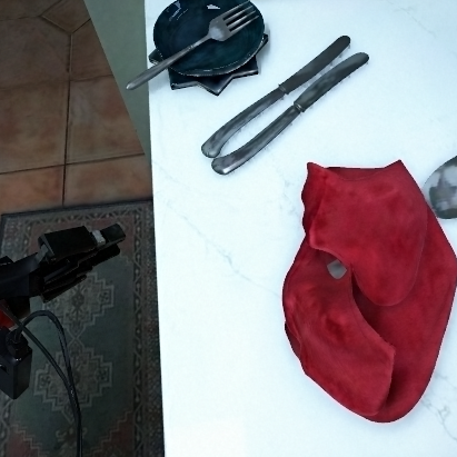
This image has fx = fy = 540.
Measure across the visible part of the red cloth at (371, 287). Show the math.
Actual span ≈ 14.1 cm
Edge pixels: (289, 271), (452, 303)
Apparent span = √((452 − 289)² + (303 − 271)²) = 166 px
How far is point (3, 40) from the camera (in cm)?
199.0
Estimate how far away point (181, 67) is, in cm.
61.9
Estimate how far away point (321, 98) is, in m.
0.610
